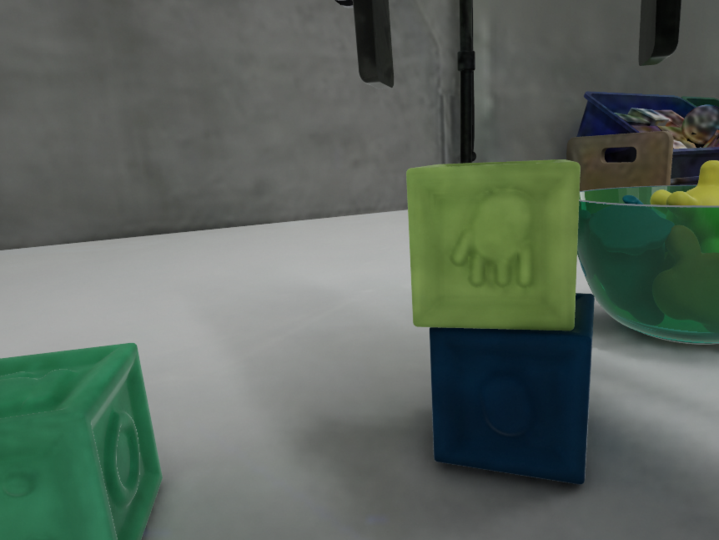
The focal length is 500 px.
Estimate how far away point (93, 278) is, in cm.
53.7
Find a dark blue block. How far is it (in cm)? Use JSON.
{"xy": [505, 381], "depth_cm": 17.1}
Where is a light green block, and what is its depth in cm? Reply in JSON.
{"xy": [523, 249], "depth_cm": 16.0}
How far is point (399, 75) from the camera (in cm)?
105.1
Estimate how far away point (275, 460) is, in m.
0.195
